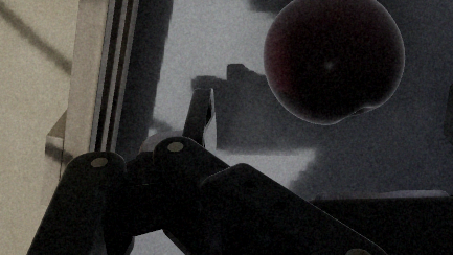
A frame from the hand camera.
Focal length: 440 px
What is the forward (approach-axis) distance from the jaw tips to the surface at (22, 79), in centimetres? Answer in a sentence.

The gripper's remaining advance to be level with the surface at (22, 79) is 2.2 centimetres.

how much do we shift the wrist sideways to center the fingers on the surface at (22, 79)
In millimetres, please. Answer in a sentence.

The sideways correction needed to align the end effector with the surface at (22, 79) is 128 millimetres left.

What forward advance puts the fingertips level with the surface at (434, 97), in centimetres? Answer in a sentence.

In the gripper's forward direction, the gap from the tips to the surface at (434, 97) measures 2.9 centimetres.

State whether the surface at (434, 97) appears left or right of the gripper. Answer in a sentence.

Relative to the end effector, the surface at (434, 97) falls on the right.

